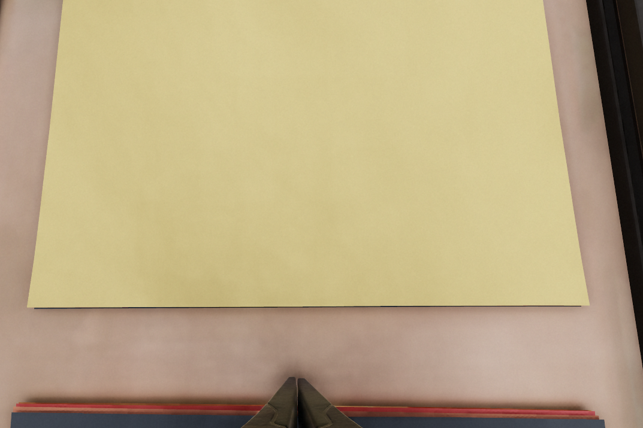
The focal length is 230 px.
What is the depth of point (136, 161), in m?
0.139
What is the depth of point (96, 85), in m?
0.144
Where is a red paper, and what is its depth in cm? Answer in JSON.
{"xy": [410, 410], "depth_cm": 12.2}
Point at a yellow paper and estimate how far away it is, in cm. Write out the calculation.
Pixel: (234, 178)
Opposite edges: (50, 122), (559, 118)
Span in the image = √((559 - 50)² + (122 - 118)²) = 509 px
Actual span ≈ 30.5 cm
Distance = focal length × actual span / span in the image = 230 × 30.5 / 509 = 13.8 cm
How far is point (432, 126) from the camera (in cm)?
13.8
